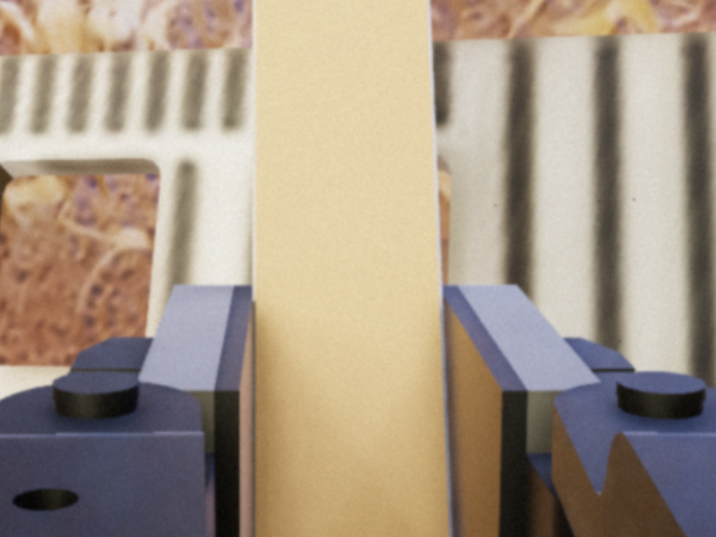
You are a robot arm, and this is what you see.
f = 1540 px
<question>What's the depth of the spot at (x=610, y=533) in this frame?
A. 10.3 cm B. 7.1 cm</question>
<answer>B</answer>
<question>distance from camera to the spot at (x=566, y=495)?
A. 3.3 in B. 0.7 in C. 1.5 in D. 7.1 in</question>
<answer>A</answer>
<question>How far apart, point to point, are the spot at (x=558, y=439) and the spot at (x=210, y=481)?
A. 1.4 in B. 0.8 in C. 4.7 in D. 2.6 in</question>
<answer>B</answer>
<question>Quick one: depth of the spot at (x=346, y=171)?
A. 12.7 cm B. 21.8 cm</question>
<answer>A</answer>
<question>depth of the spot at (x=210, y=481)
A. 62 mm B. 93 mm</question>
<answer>B</answer>
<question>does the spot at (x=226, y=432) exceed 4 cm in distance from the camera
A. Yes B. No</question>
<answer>A</answer>
